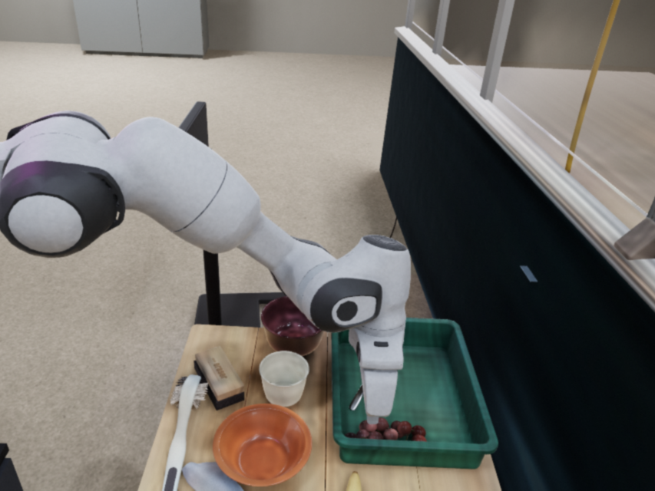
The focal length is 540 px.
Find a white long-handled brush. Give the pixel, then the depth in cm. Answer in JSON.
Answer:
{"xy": [176, 453], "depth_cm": 89.0}

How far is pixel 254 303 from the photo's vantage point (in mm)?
1952

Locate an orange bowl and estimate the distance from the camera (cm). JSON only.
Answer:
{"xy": [268, 439], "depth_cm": 94.3}

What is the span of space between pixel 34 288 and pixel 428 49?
185.7cm

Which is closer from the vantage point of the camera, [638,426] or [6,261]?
[638,426]

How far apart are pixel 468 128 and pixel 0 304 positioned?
1747 millimetres

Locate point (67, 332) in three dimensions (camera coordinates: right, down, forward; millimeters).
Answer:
(-891, 298, 1810)

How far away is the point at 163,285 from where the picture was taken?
2.072 meters

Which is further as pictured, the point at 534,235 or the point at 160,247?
the point at 160,247

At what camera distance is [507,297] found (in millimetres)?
1371

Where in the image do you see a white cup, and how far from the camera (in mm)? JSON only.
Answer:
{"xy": [290, 374], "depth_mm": 1060}

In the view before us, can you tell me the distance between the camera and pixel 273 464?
90.1cm

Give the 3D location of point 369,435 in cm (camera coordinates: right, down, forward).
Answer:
(7.2, 32.7, 92.3)

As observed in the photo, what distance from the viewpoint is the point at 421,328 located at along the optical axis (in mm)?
1153

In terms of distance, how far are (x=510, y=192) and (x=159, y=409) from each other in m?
1.153

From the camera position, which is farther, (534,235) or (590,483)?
(534,235)

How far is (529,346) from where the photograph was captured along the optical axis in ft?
4.079

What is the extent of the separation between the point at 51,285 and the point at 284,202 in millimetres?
1166

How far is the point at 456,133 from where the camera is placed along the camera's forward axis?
181.0cm

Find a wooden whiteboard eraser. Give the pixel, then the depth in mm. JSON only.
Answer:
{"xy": [210, 367], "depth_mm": 1033}

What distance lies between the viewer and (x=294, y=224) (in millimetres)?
2556
